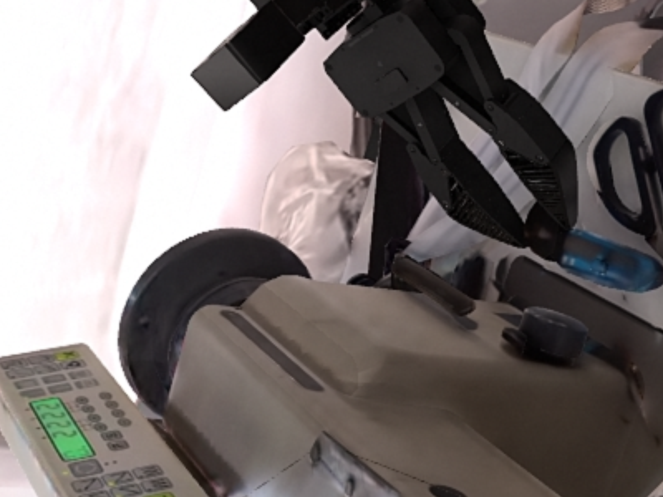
Please report the distance between the lens and the sewing machine dial at x=556, y=337. I'd estimate 721 mm.
distance camera the sewing machine lever at x=440, y=289 Estimated at 769 mm.
Looking at this photo, is the fabric strip at x=552, y=53 or the spot at x=322, y=476 farther from where the picture was taken? The fabric strip at x=552, y=53 is further away.
Identify whichever of the white fabric strips at x=614, y=45 and the spot at x=395, y=161 lies farther from the camera. Looks like the spot at x=395, y=161.
Which of these two is further from the camera: the spot at x=546, y=451, the spot at x=337, y=193? The spot at x=337, y=193, by depth.
Report the point-to-point distance between the sewing machine dial at x=556, y=337 and the fabric strip at x=552, y=53. That's roughly 226 mm.
Tell me the distance from the viewpoint to the spot at x=229, y=270. Maybe 803 mm.
Give the depth of the spot at x=479, y=91 relative to the camera. Around 734 mm.
